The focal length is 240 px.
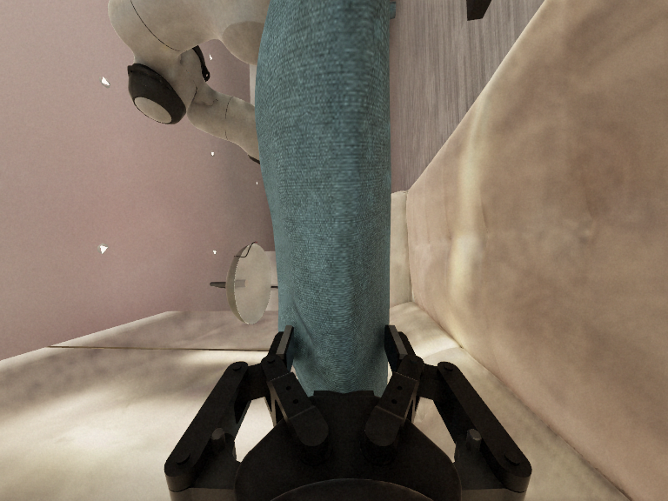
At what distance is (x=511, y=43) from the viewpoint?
958mm

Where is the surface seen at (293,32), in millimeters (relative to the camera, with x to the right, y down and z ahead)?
(-18, -94, 102)

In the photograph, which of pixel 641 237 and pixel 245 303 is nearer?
pixel 641 237

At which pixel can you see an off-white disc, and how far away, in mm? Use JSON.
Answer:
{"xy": [252, 281], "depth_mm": 1311}

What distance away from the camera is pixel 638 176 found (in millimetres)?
199

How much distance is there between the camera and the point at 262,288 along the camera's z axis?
4.430 ft

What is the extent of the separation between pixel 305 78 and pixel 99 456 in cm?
130.1

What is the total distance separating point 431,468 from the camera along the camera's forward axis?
0.287 feet

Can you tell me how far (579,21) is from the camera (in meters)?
0.241

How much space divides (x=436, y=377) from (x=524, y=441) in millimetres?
311

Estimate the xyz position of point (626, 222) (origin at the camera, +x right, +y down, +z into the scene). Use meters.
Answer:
(0.260, -0.025, 0.209)

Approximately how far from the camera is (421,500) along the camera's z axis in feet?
0.200

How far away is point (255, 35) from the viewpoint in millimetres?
323

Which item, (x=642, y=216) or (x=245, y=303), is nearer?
(x=642, y=216)

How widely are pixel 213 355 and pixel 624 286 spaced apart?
74.44 inches

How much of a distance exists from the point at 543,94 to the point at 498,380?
0.469 m

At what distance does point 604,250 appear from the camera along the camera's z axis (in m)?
0.228

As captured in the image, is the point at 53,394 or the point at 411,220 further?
the point at 53,394
